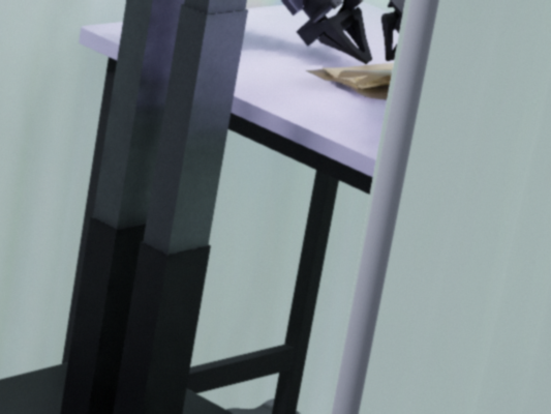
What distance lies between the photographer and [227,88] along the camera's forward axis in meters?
3.229

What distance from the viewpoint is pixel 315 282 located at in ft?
13.711

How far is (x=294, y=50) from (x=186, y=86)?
22.58 inches

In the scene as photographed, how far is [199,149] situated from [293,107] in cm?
27.8

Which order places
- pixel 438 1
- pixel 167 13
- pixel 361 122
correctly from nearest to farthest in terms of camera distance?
pixel 438 1 → pixel 167 13 → pixel 361 122

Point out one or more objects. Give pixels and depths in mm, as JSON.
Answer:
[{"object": "brown paper envelope", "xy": [383, 91], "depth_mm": 3613}]

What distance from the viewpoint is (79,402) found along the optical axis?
3400 mm

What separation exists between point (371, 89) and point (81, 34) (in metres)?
0.427

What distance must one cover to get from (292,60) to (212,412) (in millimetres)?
520

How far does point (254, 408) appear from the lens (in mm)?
4351

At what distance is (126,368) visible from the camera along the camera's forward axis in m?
3.330

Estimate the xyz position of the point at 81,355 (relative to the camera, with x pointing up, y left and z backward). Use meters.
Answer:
(-0.197, 0.258, -3.385)

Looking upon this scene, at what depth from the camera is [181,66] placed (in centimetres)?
319.2

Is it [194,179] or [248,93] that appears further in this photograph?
[248,93]

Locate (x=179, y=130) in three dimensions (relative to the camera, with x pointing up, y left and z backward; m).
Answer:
(0.095, 0.121, -3.210)

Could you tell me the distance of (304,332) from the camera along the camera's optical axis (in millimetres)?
4204

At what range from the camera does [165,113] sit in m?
3.221

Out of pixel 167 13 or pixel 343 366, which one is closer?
pixel 343 366
